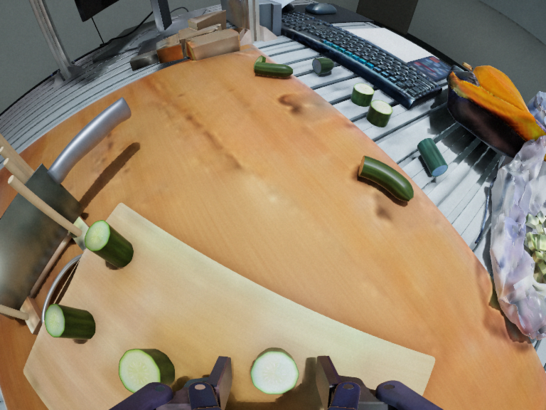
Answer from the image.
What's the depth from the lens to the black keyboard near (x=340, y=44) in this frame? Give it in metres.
That's 0.40 metres.
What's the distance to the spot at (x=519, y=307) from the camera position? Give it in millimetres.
Estimated at 151 millimetres.
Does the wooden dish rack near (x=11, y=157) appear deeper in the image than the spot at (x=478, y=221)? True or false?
false
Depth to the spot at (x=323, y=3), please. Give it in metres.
Somewhere near 0.56 metres.
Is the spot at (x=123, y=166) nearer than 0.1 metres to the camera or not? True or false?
false
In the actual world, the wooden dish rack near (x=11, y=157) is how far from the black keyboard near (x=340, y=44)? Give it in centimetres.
Around 55 centimetres, point to point.
